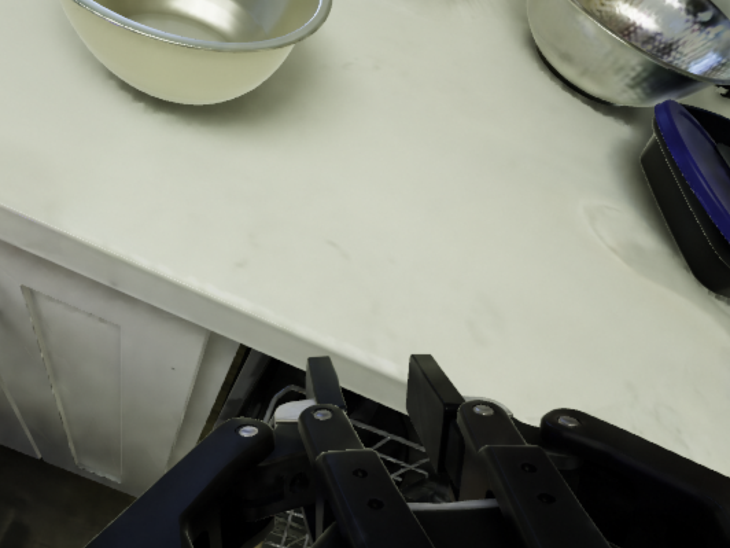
Operator question: how far should I jog the arm left/right and up/down to center on the spot at (x=704, y=422)? A rough figure will do.
28 centimetres to the right, then 12 centimetres down
tool tip to the spot at (x=132, y=355), distance please
A rough figure will do.
33 centimetres
Find: distance between gripper tips and the spot at (x=30, y=113). A rough figure will do.
29 centimetres
